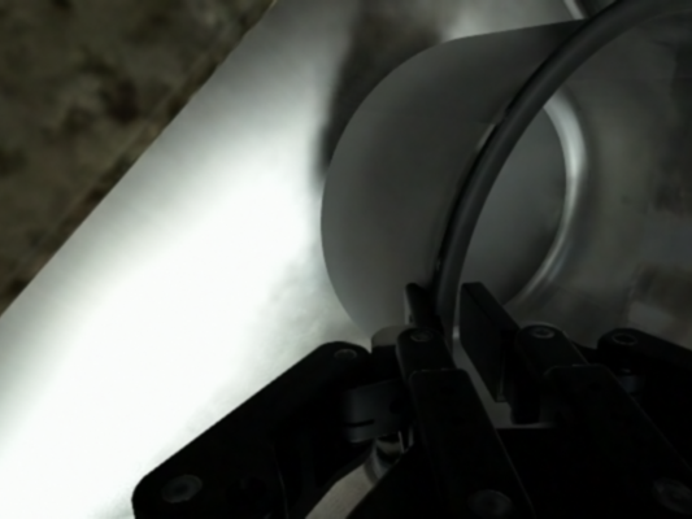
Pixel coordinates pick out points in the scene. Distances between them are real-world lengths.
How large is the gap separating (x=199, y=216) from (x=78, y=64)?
168 millimetres

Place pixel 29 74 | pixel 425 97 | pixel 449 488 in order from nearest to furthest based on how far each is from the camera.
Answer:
pixel 449 488
pixel 29 74
pixel 425 97

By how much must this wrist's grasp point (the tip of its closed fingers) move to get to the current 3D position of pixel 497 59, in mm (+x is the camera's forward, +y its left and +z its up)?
(5, -20, 86)

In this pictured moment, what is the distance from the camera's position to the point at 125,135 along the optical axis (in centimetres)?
10.2

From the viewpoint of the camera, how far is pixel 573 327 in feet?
0.997

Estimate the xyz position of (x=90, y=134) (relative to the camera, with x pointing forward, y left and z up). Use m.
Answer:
(0.100, 0.048, 0.024)

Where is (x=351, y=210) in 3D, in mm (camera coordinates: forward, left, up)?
(218, -2, 20)

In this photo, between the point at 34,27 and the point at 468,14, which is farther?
the point at 468,14

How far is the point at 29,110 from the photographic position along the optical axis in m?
0.095

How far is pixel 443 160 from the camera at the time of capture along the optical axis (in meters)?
0.163

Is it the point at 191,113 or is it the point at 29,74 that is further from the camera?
the point at 191,113

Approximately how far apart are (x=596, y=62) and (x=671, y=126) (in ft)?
0.160

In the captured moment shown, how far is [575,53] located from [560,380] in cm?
8.7

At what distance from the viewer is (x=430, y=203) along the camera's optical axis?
0.163 m

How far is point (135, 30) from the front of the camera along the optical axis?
0.320 feet

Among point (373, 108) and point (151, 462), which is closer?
point (373, 108)

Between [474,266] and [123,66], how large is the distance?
24.7cm

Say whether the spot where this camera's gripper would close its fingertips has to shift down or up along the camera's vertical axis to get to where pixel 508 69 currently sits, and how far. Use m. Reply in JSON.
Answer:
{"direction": "up", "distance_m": 0.078}

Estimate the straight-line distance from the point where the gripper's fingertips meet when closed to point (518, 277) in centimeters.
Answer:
17.4

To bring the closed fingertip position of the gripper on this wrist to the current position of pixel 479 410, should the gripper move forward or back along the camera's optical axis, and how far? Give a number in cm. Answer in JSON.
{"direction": "back", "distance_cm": 8.2}

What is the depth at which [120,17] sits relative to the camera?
0.096 meters

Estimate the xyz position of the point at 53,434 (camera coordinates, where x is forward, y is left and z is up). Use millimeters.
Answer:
(269, 147, -88)

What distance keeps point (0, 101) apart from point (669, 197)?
11.49 inches

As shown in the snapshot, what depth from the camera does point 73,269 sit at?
9.72 inches

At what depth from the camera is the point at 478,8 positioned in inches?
11.06

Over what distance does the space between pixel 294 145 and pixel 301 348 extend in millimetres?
119

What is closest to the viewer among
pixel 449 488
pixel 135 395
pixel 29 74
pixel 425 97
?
pixel 449 488
